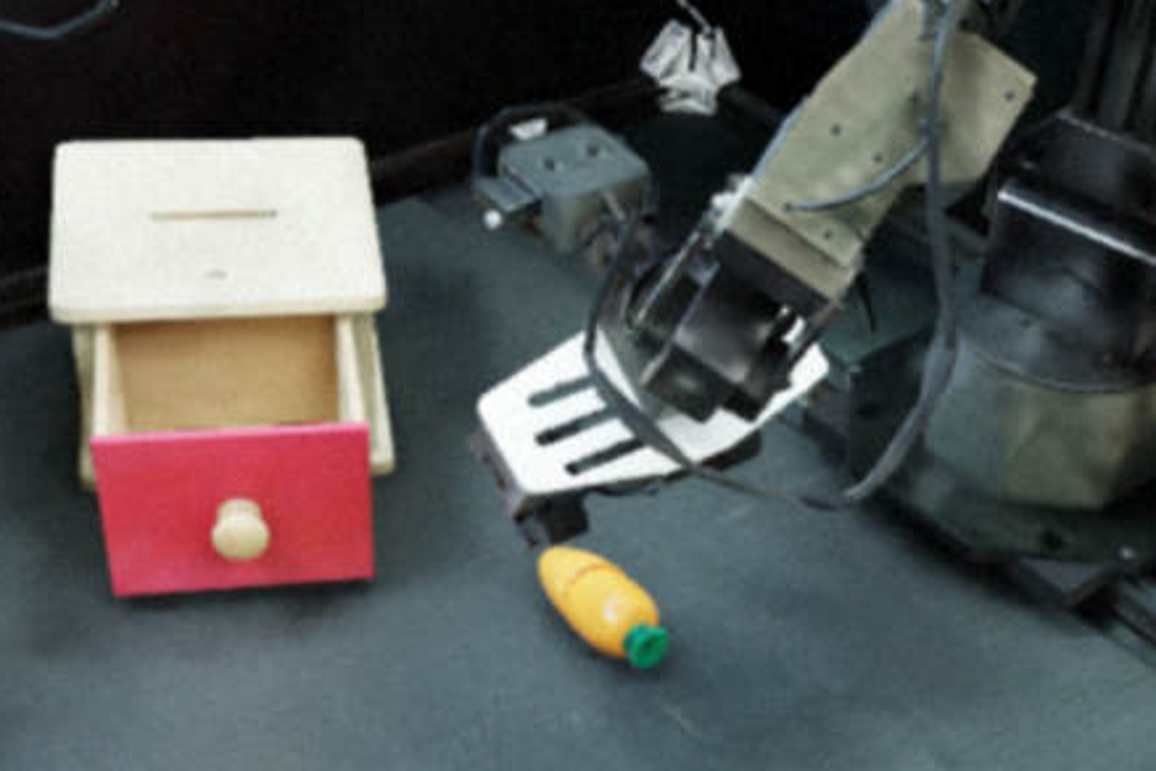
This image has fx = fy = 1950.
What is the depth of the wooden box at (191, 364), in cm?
90.4
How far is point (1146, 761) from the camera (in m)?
0.909
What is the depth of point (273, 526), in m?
0.887
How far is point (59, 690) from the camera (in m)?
0.861
